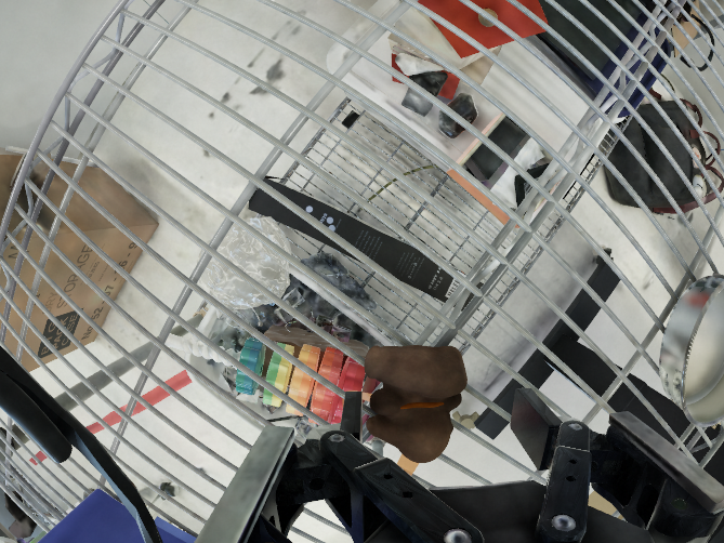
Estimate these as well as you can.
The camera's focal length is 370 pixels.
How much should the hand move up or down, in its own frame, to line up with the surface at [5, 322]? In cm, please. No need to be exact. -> 3 up
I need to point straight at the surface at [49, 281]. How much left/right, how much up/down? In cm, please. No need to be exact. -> 23 left / 6 up
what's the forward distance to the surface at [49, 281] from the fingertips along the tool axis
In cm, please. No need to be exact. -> 1
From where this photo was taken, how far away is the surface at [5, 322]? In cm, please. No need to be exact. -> 17
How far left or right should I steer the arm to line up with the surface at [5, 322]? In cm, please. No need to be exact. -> 29 left
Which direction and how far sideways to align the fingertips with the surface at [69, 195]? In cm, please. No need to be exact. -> 21 left
